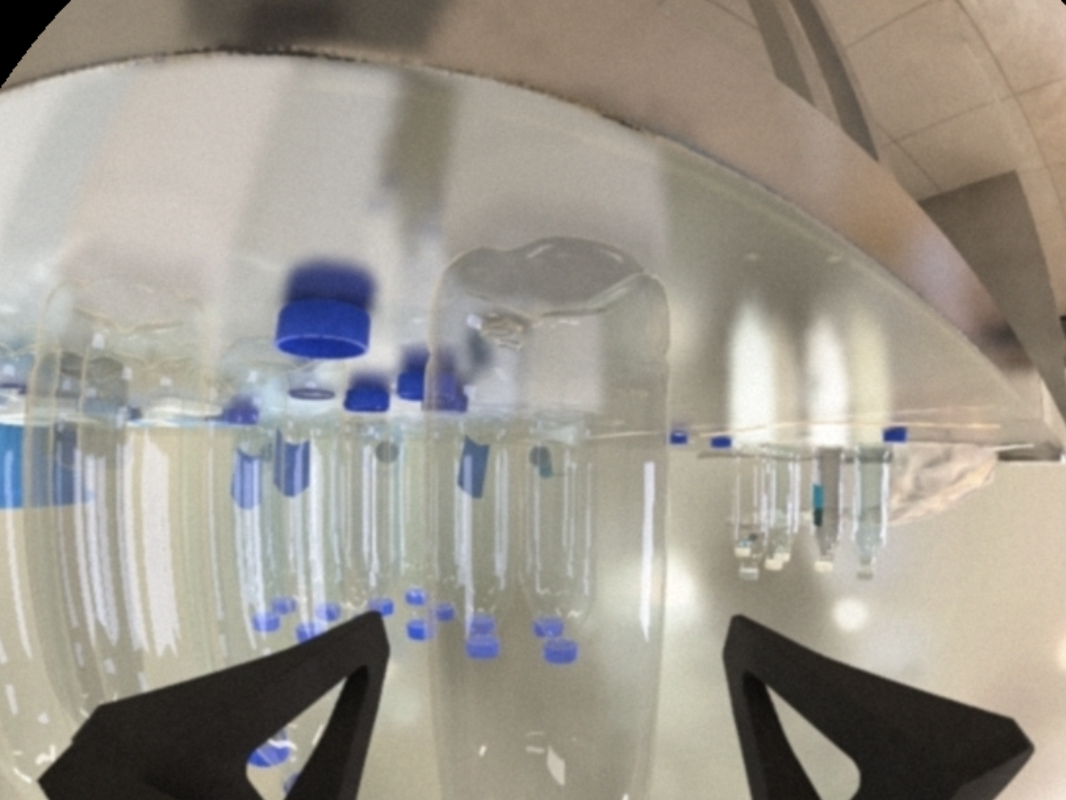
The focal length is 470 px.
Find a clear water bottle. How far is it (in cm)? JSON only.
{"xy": [536, 533], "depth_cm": 7.8}
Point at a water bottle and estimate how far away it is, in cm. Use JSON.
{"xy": [752, 483], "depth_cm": 62.2}
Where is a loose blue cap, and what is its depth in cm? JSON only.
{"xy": [351, 335], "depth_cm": 11.7}
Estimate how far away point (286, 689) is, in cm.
6.4
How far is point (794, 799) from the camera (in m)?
0.074
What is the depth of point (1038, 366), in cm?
81.4
